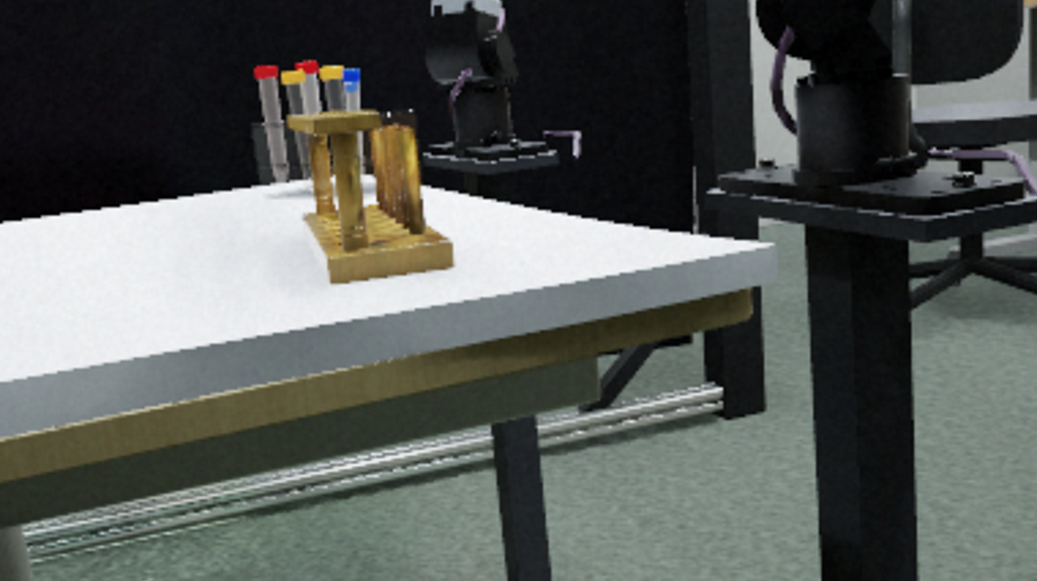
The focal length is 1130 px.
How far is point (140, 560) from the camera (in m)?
1.798
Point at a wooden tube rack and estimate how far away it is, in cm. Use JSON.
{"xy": [394, 222], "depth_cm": 70.2}
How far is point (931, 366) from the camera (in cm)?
233.0
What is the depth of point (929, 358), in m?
2.388
